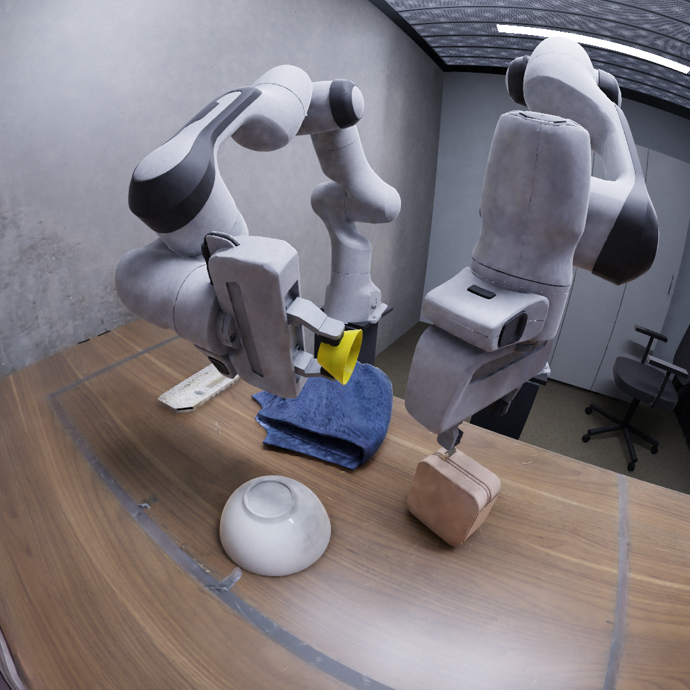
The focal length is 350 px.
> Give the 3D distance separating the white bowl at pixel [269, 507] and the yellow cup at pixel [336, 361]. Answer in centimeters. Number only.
18.6
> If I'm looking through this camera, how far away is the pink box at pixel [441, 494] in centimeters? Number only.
36.0
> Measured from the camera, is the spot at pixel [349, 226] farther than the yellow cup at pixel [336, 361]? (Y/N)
Y
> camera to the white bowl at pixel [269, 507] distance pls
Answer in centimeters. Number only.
34.5
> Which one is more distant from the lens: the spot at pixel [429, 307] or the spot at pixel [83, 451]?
spot at pixel [83, 451]
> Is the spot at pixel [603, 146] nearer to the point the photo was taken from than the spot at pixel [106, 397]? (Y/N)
Y
